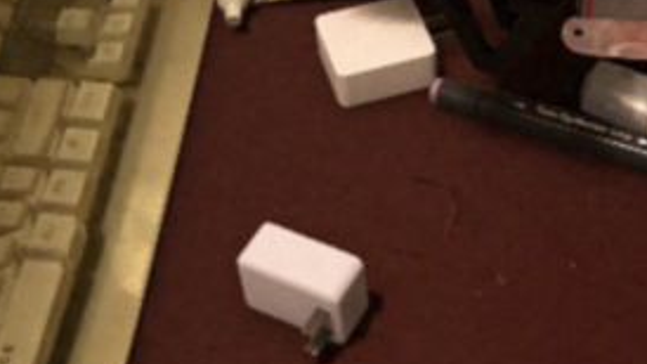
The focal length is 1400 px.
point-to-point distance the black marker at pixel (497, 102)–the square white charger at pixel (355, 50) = 7 cm
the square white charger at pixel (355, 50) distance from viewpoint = 66 cm
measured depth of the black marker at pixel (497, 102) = 64 cm
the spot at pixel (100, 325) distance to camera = 59 cm
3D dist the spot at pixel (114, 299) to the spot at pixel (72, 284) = 2 cm
